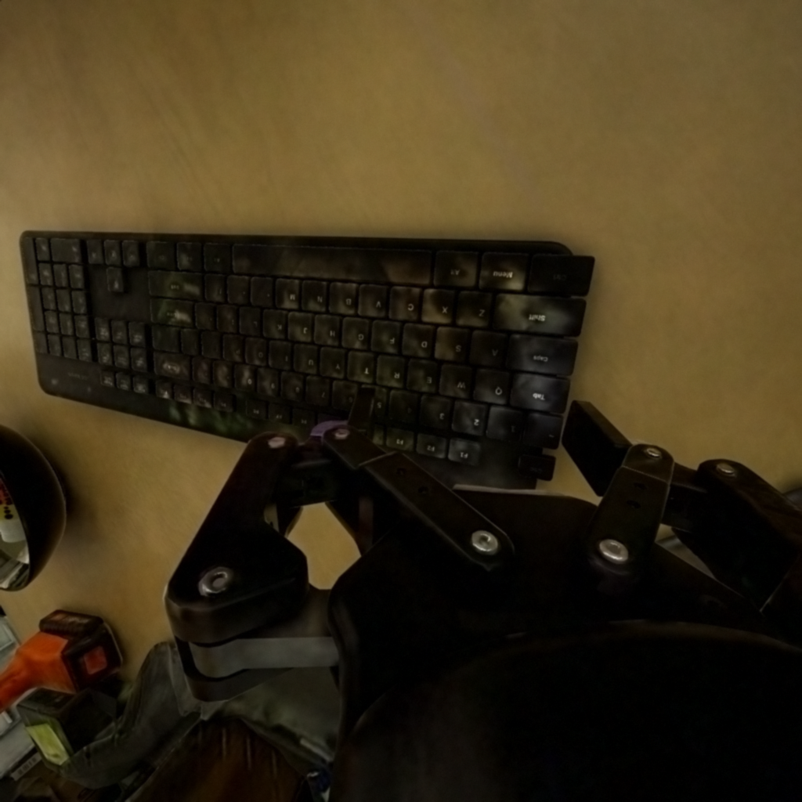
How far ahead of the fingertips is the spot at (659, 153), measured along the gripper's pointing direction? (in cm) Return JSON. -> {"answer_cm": 4.8}
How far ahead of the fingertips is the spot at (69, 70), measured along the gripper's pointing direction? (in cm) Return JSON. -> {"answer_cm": 19.2}
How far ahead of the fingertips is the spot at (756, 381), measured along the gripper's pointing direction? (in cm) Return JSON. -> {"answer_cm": 1.2}
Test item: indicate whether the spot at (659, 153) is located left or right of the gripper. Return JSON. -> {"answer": "right"}
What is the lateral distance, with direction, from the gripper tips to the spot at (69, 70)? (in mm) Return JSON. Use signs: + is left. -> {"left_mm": 277}
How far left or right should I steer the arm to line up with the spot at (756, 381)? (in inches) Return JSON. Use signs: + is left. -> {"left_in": -5.4}
